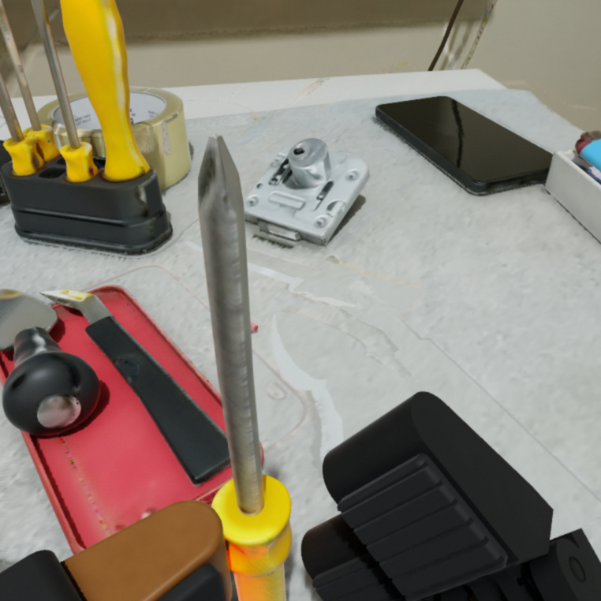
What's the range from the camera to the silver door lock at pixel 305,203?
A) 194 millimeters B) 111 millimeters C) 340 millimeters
C) 340 millimeters
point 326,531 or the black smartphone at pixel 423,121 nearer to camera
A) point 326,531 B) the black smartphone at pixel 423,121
A) point 326,531
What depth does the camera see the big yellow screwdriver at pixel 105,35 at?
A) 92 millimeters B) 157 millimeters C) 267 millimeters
C) 267 millimeters
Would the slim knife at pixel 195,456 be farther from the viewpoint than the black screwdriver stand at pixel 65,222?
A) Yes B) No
B) No
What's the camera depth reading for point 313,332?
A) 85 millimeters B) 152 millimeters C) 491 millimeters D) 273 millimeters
D) 273 millimeters
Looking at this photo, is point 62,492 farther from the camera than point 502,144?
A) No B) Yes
A) No
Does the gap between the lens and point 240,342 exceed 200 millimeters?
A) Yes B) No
B) No
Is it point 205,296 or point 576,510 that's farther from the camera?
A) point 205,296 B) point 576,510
A) point 205,296
